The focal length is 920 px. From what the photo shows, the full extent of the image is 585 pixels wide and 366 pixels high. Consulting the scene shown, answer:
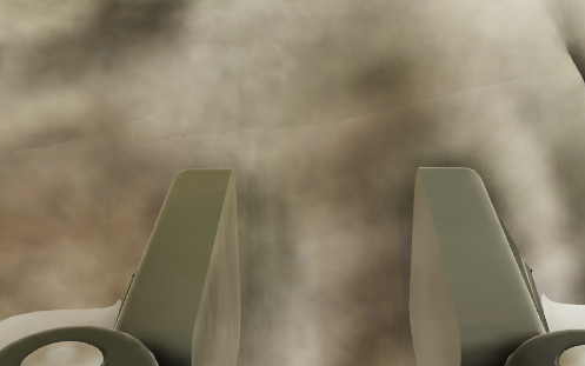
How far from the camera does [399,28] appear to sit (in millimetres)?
110

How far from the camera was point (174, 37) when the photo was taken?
11.3 cm

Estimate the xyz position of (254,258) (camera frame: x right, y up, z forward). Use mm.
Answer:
(-5, -9, 116)

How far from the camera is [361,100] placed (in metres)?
0.11

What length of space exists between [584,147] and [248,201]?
0.04 m

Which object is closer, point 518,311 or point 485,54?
point 518,311

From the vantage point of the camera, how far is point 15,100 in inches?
4.55

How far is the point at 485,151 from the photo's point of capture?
10.8 centimetres

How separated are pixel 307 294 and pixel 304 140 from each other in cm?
2.0

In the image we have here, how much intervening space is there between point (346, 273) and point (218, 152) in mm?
23

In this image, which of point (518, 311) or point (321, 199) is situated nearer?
point (518, 311)

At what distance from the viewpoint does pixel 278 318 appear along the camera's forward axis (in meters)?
0.12

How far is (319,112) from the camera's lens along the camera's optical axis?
0.370ft

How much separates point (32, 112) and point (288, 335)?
0.143 feet

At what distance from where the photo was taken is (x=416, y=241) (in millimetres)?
99

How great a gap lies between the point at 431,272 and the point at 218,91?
40 mm

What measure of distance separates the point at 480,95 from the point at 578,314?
0.131ft

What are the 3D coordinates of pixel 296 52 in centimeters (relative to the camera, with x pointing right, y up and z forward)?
(0.0, 1.6, 11.2)

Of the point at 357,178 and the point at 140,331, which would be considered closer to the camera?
the point at 140,331

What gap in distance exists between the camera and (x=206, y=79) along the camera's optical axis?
11.2 cm

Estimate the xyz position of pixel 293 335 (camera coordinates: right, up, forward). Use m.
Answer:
(0.000, -0.020, 0.121)
